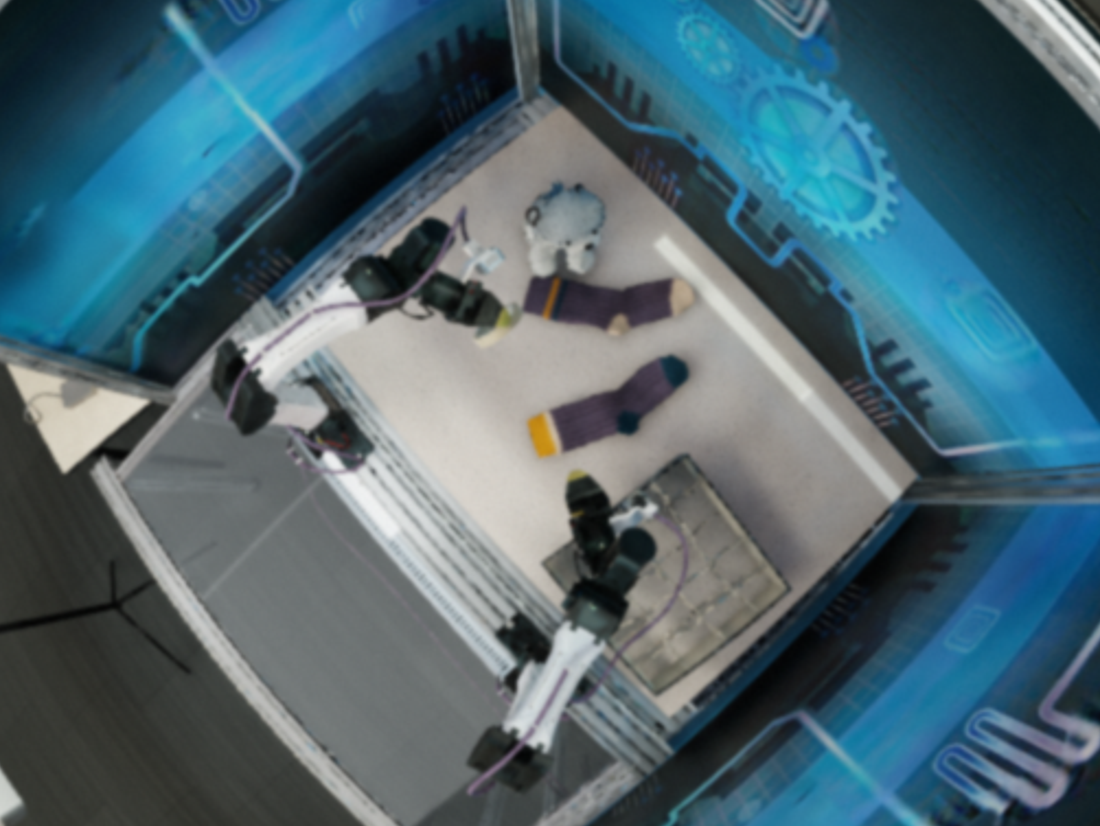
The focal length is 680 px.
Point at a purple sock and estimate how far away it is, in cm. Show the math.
Pixel: (643, 386)
Edge pixels: (534, 448), (688, 375)
Apparent size = sqrt((688 - 534)**2 + (448 - 375)**2) = 170 px
True size ~ 31.9 cm
Distance from the camera = focal length * true size / apparent size = 680 * 31.9 / 170 = 127.6 cm
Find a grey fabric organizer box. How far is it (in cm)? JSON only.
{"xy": [748, 614], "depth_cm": 119.5}
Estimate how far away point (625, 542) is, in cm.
91.6
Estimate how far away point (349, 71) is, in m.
0.94
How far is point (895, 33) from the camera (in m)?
0.59
